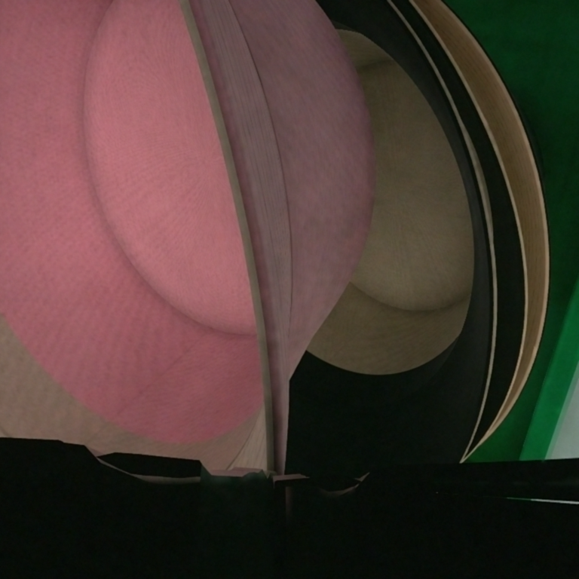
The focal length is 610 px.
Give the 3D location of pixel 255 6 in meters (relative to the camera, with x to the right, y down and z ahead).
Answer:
(-0.007, -0.054, 0.118)

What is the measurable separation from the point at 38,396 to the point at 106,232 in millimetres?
78

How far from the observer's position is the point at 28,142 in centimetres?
24.7

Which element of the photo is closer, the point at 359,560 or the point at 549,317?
the point at 359,560

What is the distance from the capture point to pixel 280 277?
0.08m

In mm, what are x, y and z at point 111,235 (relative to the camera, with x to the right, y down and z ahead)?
(-78, -24, 268)

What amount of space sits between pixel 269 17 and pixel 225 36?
0.191 ft

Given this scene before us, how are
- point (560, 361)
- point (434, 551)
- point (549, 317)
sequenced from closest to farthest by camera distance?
point (434, 551)
point (560, 361)
point (549, 317)

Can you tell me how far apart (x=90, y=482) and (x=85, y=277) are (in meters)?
0.25

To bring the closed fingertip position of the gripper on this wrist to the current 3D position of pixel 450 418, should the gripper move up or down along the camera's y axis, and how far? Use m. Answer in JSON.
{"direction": "down", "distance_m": 0.023}

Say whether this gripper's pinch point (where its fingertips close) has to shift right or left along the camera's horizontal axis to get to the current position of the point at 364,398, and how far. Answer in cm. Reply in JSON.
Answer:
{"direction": "right", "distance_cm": 3.8}

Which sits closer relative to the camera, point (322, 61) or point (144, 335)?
point (322, 61)

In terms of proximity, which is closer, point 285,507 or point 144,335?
point 285,507

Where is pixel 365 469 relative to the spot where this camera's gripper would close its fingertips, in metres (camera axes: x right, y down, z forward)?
(0.035, 0.055, 0.187)

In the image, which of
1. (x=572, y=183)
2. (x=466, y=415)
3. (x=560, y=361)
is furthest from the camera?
(x=572, y=183)

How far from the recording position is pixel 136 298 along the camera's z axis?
0.26m

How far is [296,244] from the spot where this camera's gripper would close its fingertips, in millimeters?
51

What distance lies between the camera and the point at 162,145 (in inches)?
9.32

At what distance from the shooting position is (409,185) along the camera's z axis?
327 mm

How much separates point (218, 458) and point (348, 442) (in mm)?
129

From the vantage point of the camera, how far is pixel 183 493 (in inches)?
1.05

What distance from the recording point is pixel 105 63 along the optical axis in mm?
240

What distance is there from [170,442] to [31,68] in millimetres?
150

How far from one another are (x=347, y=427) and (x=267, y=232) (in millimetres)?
235

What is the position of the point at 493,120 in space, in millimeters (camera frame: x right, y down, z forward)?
(73, -61, 220)

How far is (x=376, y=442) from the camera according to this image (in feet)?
0.88

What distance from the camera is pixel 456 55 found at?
21.6 cm
